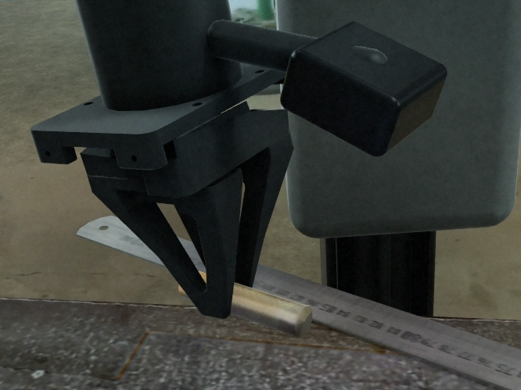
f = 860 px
how long the yellowish short stick in real life
Measure in mm. Spell it out.

thirty-six millimetres

Is the yellowish short stick more than 25 millimetres in width?

no

Of the two, the long steel ruler @ (386, 323) and the yellowish short stick, which is closest to the camera?

the yellowish short stick

